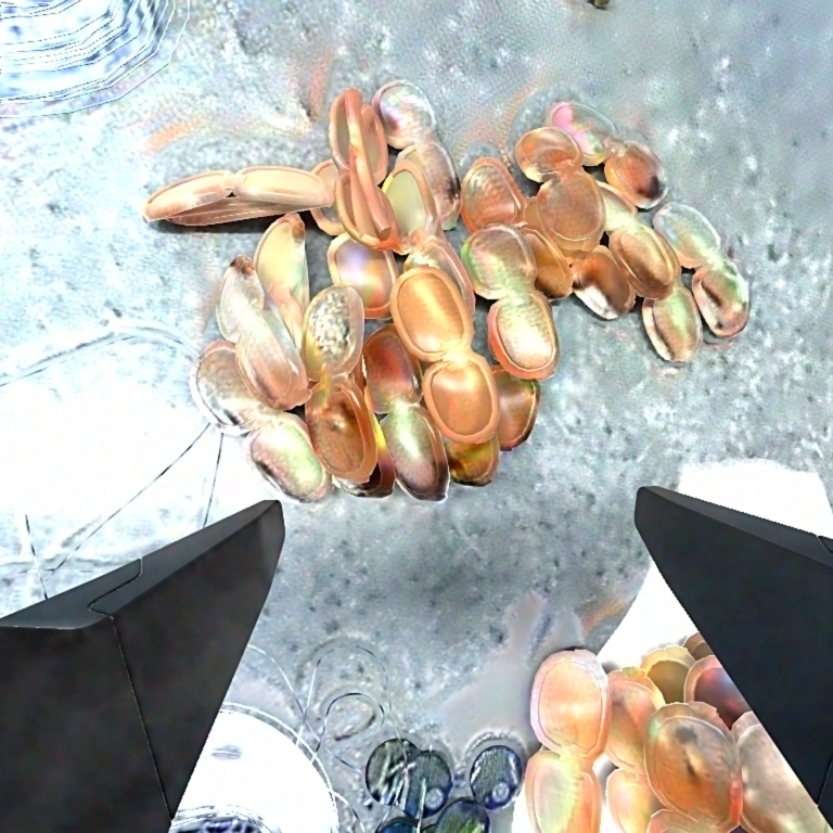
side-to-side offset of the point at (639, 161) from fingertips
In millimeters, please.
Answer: right 149
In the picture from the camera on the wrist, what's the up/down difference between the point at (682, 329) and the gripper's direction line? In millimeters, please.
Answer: up 27
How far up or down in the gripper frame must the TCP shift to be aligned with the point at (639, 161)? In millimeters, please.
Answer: up 142
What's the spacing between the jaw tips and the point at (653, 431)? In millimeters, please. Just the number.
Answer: 250
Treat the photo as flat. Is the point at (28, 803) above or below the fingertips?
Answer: below
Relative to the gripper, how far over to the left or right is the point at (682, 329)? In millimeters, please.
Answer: right 174
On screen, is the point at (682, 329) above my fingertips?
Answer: yes
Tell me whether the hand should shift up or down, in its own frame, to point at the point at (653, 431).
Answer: down
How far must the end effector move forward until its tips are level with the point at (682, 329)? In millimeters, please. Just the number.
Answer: 209
